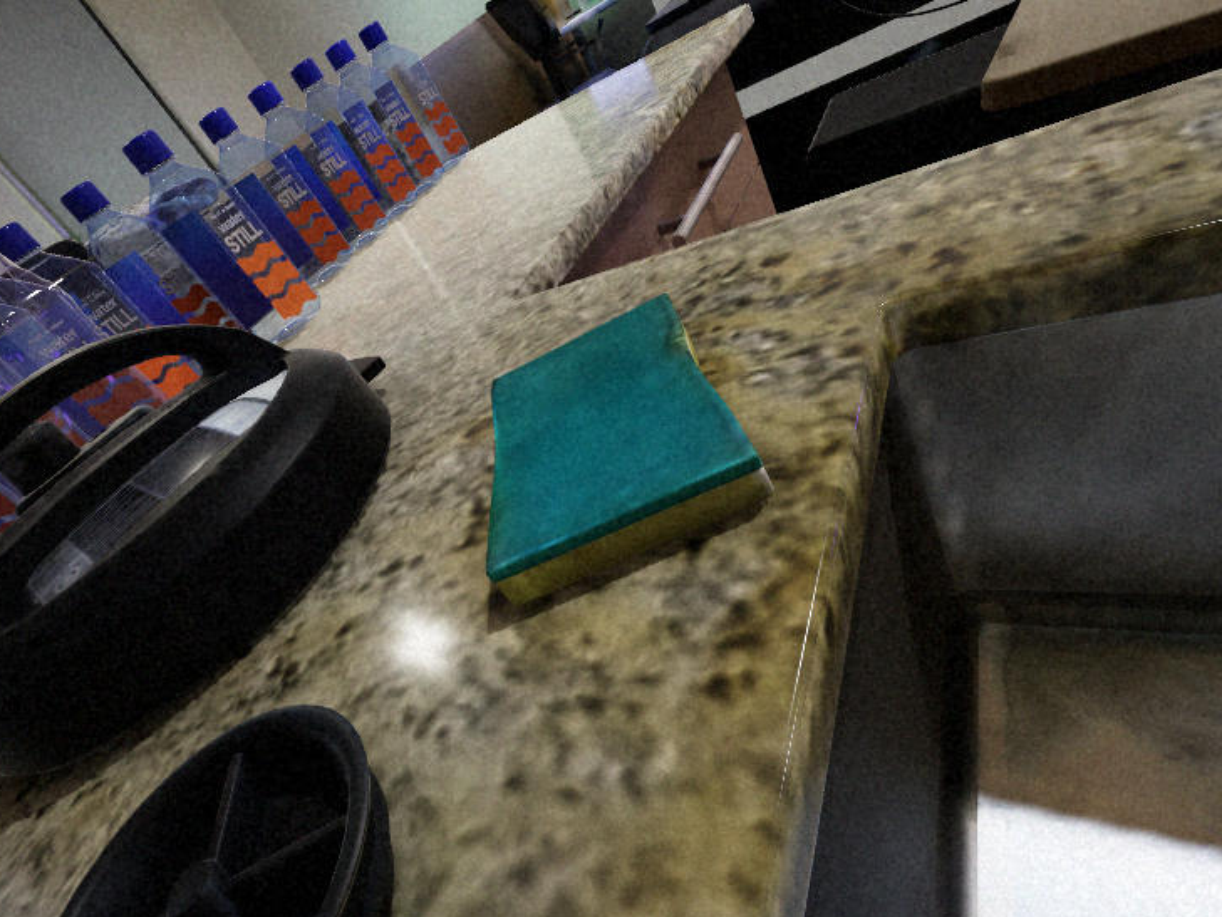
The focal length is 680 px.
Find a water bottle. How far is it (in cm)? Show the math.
Location: (247, 295)
Endpoints: (183, 264), (248, 206)
Size in pixels = sqrt((248 - 183)**2 + (264 - 206)**2) = 87 px
Actual size ~ 7.5 cm
Depth = focal length * actual size / size in pixels = 680 * 7.5 / 87 = 58.6 cm
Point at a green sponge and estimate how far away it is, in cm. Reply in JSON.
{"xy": [676, 461], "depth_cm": 17.3}
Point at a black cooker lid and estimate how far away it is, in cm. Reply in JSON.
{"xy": [183, 554], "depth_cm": 22.7}
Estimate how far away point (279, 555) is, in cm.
24.2
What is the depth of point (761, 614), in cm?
14.3
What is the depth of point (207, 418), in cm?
30.6
